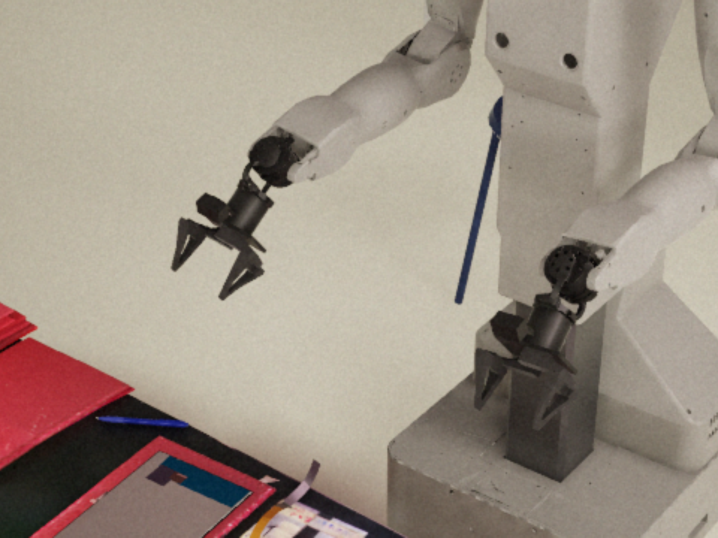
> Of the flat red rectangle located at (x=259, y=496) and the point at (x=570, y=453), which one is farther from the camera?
the point at (x=570, y=453)
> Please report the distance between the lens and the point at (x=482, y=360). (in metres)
2.37 meters
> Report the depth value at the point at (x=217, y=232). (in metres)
2.63 meters
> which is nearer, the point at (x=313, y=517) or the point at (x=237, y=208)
the point at (x=313, y=517)
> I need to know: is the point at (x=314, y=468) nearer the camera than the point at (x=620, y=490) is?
yes
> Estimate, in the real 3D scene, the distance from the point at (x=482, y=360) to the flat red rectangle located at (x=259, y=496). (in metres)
0.35 meters
